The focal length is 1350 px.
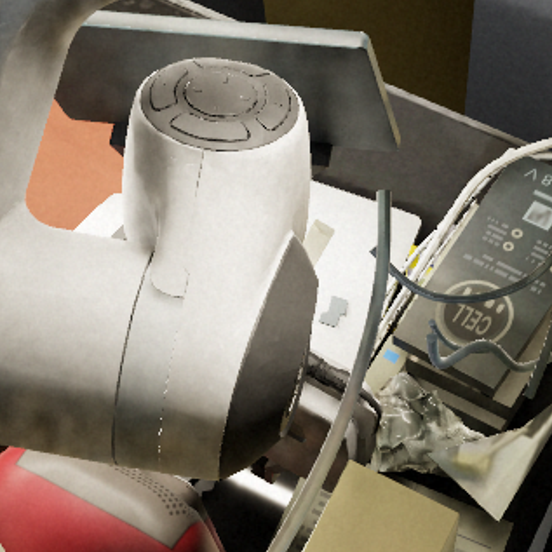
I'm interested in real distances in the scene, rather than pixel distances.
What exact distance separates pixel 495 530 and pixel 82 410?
382 mm

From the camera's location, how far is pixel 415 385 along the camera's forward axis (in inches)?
33.47

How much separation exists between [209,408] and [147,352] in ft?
0.110

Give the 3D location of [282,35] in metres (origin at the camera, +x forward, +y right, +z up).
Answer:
(0.640, 0.003, 0.115)

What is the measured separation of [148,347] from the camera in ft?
1.791

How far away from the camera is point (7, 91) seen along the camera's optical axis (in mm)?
530

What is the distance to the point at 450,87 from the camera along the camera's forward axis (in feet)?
6.331

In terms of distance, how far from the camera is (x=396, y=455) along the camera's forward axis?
851 mm

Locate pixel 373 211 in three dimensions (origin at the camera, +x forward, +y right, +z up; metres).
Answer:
(0.954, 0.069, 0.046)

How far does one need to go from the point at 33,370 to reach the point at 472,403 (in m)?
0.390

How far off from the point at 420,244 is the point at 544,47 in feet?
0.962

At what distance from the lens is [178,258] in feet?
1.822

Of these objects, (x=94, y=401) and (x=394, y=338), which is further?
(x=394, y=338)

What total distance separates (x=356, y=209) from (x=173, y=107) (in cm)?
39.7

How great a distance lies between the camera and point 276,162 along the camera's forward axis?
1.865ft

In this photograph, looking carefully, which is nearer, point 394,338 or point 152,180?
point 152,180

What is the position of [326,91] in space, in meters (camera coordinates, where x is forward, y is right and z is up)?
(0.685, 0.026, 0.094)

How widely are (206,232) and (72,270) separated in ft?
0.186

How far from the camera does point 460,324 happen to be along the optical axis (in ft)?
2.801

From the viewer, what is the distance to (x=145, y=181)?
58.6 cm
